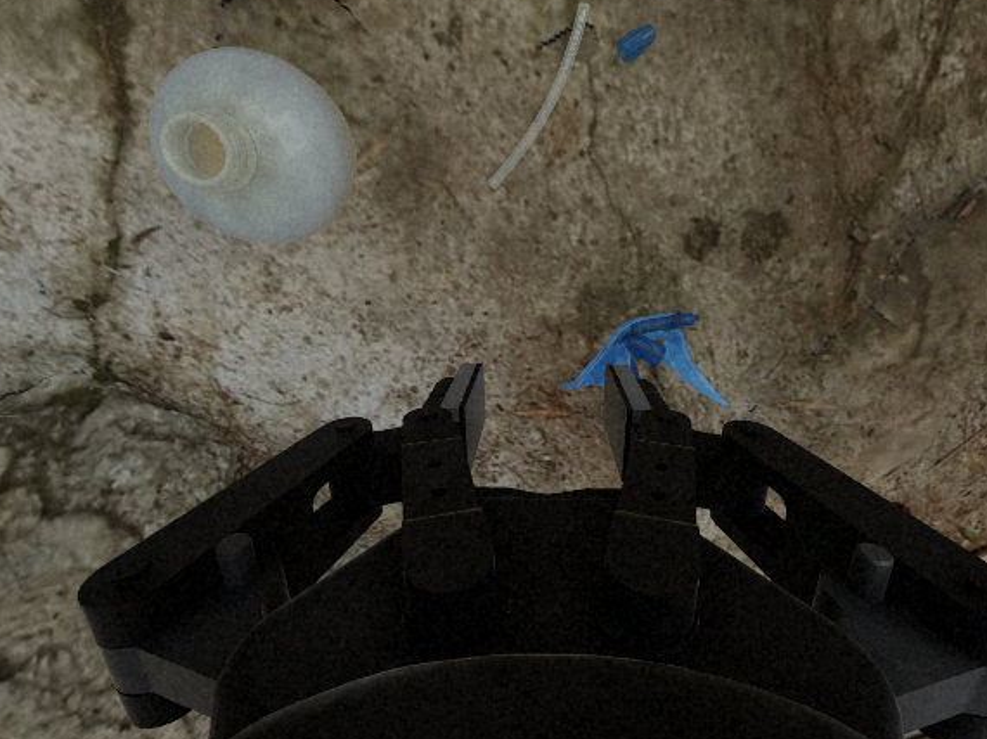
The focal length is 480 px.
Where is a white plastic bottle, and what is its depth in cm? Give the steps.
Position in the image: (265, 149)
Endpoints: (188, 209), (315, 82)
Size in the image = sqrt((315 - 188)^2 + (209 - 82)^2) = 180 px
Real size ≈ 7.6 cm
Distance from the camera = focal length * real size / size in the image = 480 * 7.6 / 180 = 20.3 cm
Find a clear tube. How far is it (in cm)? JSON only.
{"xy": [565, 63], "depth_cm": 23.7}
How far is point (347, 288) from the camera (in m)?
0.279
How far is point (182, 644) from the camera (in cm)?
6.8
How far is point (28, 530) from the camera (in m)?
0.212
